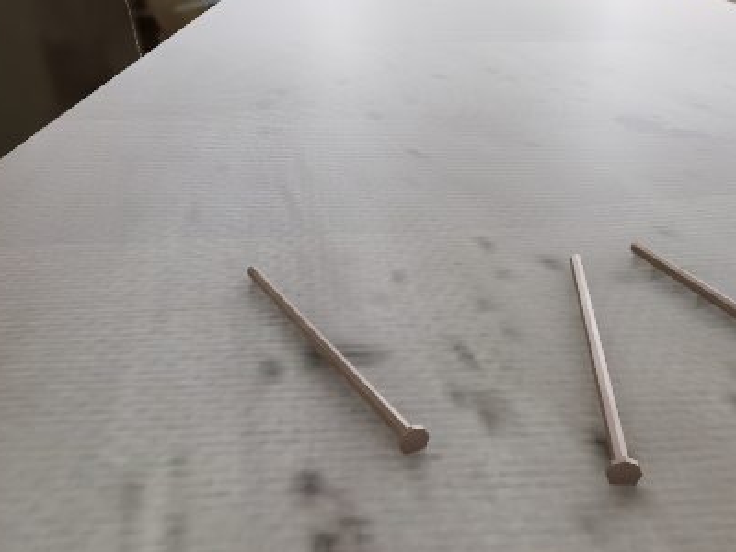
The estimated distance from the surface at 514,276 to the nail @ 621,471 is 2.3in.
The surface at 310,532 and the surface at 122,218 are 4.6in apart.
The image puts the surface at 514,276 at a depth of 5.5in.
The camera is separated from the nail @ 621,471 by 3.4in.
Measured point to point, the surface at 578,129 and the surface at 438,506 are 6.7in apart.
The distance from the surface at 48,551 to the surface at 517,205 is 4.8in.
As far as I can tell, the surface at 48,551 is 3.4in from the camera.
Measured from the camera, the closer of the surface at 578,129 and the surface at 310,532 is the surface at 310,532.
